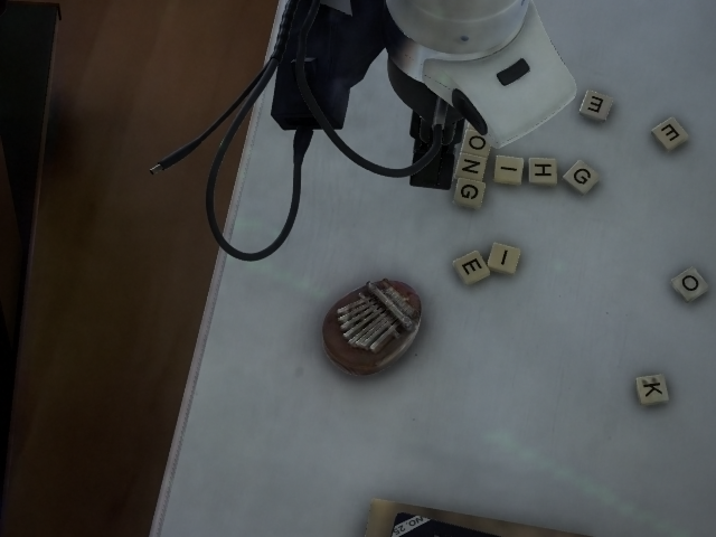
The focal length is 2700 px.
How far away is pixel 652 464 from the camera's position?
1.77 m

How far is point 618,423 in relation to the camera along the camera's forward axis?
1.78 metres

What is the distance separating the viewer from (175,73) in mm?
2590

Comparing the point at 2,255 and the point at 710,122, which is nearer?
the point at 710,122

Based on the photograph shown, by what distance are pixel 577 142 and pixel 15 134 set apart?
27.62 inches

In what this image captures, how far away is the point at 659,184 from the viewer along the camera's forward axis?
1860mm

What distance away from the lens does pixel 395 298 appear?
1792 mm

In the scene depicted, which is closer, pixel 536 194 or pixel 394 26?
pixel 394 26

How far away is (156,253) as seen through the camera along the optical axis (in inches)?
98.82

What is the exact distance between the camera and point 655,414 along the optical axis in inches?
70.41

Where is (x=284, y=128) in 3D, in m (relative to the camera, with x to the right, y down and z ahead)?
(-0.045, -0.087, 1.673)

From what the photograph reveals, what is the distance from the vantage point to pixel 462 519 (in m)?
1.72

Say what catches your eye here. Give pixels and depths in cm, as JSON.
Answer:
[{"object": "brown kalimba", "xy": [367, 328], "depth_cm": 178.1}]

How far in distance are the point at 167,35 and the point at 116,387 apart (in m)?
0.37

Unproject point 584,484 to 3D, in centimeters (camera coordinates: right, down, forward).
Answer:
(14.8, 14.2, 176.6)

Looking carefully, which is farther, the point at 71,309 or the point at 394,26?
the point at 71,309

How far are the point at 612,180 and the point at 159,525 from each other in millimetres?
394

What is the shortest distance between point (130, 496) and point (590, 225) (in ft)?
2.33
